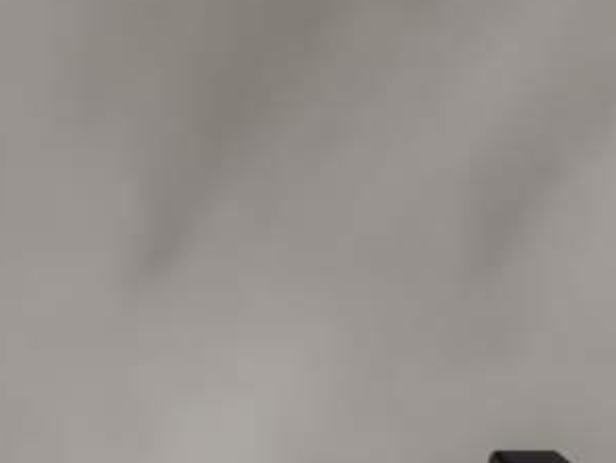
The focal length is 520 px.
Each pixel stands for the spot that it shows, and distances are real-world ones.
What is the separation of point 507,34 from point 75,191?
0.092 metres

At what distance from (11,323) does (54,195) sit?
28 mm

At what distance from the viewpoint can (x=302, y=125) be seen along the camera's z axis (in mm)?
105

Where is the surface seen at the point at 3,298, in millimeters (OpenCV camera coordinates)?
(-62, 14, 101)

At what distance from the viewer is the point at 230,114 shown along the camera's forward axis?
0.103 meters

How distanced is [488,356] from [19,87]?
10.9 centimetres

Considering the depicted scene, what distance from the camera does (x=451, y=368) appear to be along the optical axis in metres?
0.109

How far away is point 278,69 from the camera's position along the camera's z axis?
0.104 m

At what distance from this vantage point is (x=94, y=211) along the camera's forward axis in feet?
0.334

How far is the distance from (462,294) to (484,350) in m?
0.012

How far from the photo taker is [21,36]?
3.92 inches

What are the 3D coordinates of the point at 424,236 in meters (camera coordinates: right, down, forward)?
(0.023, 0.001, 0.107)

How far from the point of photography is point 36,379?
0.102m

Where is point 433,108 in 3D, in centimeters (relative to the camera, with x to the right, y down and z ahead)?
(2.4, -2.5, 10.7)

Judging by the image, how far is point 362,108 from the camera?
10.5 cm

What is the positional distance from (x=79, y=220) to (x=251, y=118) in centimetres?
4.0

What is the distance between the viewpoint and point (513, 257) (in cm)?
10.9
